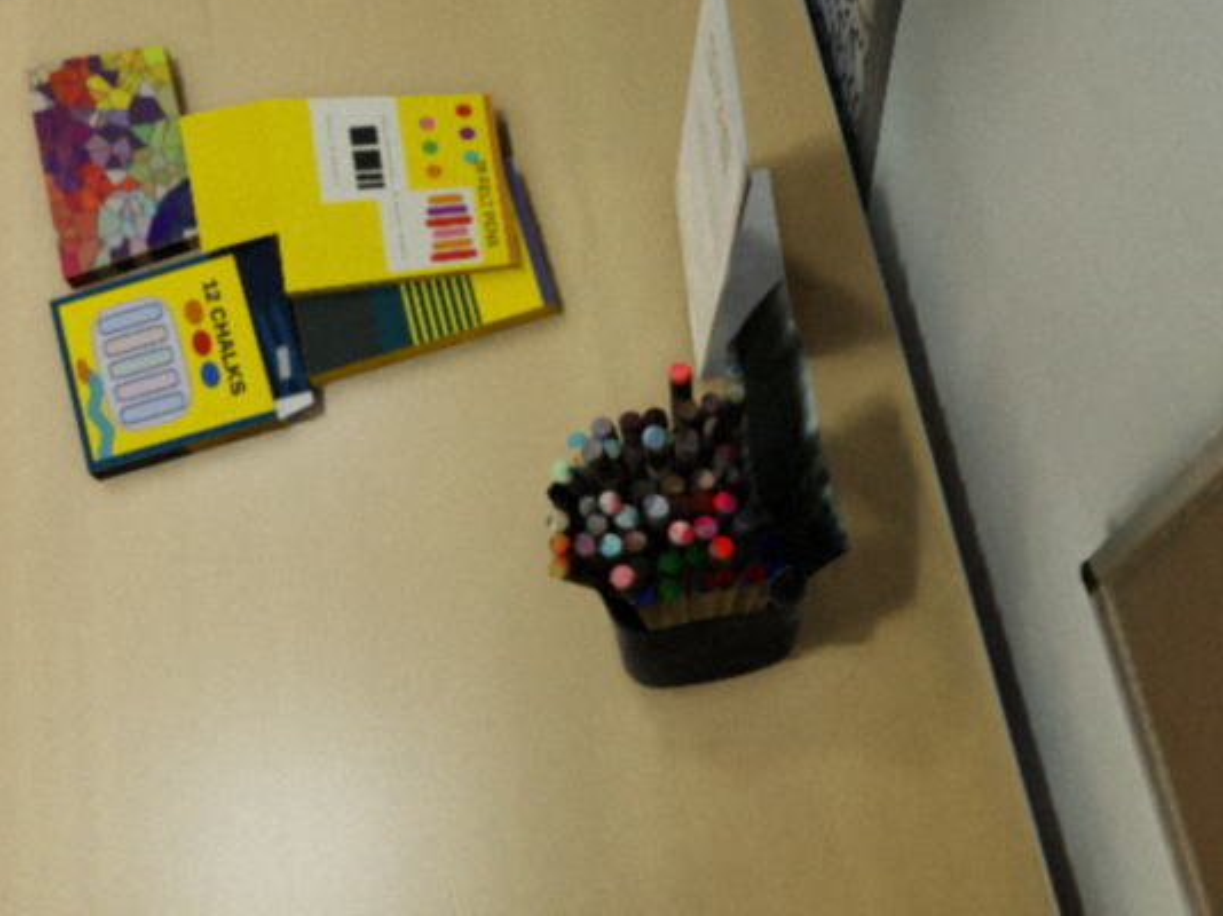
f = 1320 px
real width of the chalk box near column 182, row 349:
16.7 cm
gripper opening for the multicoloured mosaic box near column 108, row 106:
10.9 cm
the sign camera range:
81.6 cm
